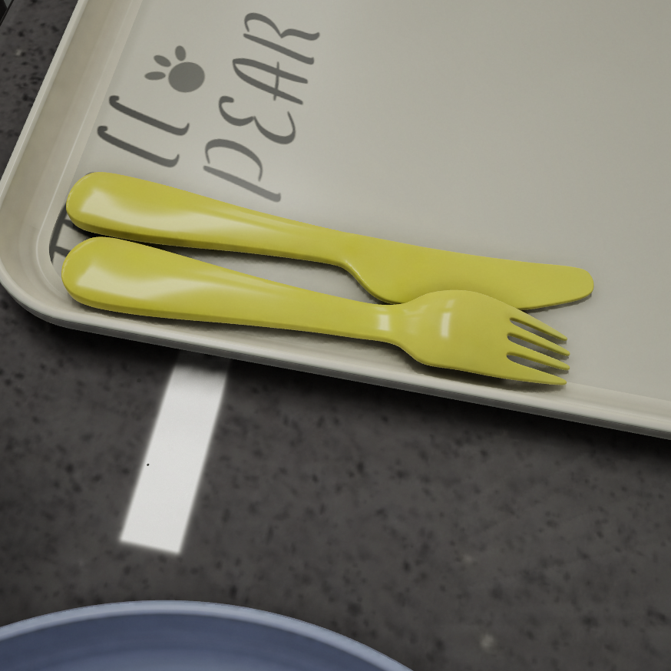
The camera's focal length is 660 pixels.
From where the picture was taken, the yellow plastic fork at pixel (151,281) is about 19.7 cm away.
Seen from the camera, the yellow plastic knife at pixel (143,206) lies at a depth of 20.7 cm.
Between the spot at (114,41) and the spot at (96,358), the one more in the foreground is the spot at (96,358).
In the depth comparison of the spot at (601,386) and the spot at (137,616), the closer one is the spot at (137,616).
The spot at (17,188) has a depth from the camera of 20.4 cm.
The distance from the camera to the spot at (320,239) comes out to 21.0 cm.
The camera depth at the spot at (370,450) is 19.4 cm.
The yellow plastic fork at pixel (151,281) and the spot at (320,239) are 5.4 cm apart.
